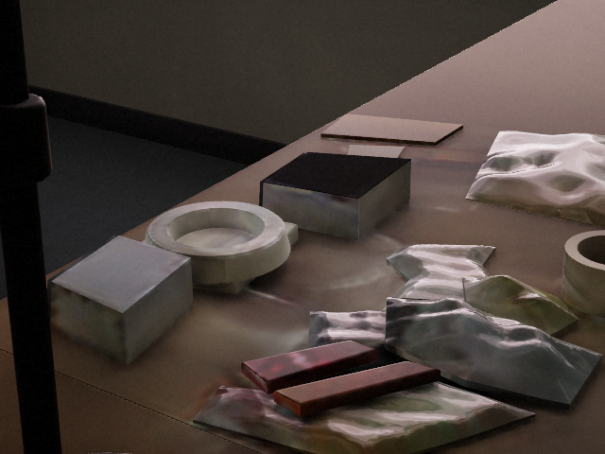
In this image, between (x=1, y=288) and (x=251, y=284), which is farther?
(x=1, y=288)

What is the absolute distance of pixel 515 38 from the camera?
1.556 metres

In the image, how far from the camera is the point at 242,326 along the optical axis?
86.2cm

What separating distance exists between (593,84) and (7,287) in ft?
3.180

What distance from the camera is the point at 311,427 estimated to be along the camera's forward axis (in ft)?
2.387

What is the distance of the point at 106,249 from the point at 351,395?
0.243 m

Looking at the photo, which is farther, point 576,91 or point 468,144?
point 576,91

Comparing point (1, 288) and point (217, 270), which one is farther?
point (1, 288)

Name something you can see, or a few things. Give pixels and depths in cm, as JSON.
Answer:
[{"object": "brown card", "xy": [436, 130], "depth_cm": 122.2}, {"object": "small box", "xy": [135, 283], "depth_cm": 83.5}, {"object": "off-white ring", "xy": [247, 246], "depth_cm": 90.8}]

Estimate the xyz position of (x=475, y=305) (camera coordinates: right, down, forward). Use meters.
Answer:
(0.124, 0.057, 0.860)

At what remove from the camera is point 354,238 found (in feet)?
3.259

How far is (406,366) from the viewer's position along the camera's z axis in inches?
30.28

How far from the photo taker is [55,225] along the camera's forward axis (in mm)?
2878

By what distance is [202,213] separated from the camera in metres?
0.975

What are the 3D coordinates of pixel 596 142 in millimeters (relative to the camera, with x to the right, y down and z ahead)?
(278, -80, 1133)

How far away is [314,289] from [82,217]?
2084 millimetres

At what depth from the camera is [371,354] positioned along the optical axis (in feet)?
2.586

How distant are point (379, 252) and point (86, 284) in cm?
25.5
